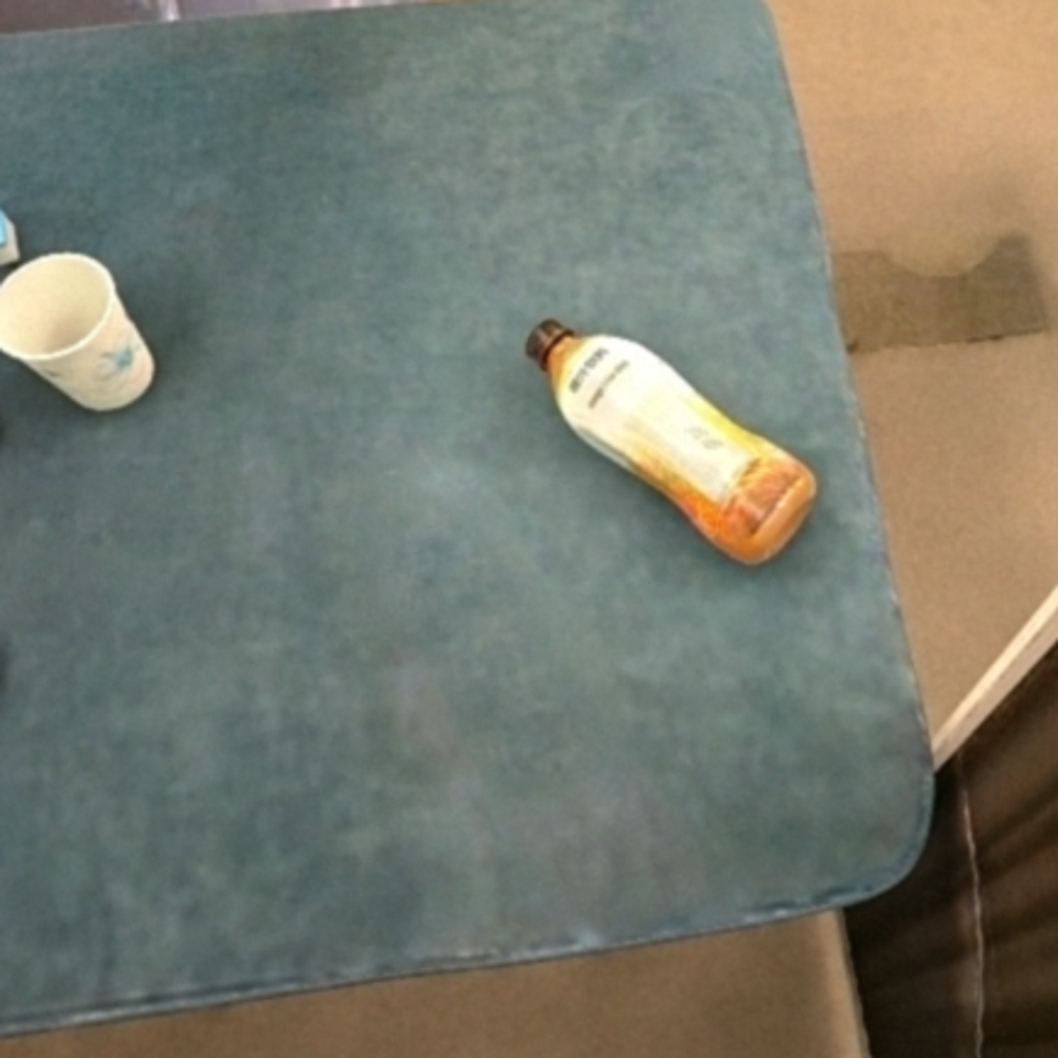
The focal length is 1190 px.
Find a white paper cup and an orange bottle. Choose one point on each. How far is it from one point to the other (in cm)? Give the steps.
White paper cup: pixel (76, 316), depth ≈ 76.2 cm
Orange bottle: pixel (612, 377), depth ≈ 70.4 cm
Difference in the image plane ≈ 34.9 cm
Depth difference = 76.2 - 70.4 = 5.8 cm
Total distance = sqrt(difference in the image plane^2 + depth difference^2) = sqrt(34.9^2 + 5.8^2) = 35.4 cm
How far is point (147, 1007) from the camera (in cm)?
60.1
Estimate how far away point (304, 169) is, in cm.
86.2
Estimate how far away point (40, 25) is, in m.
1.101
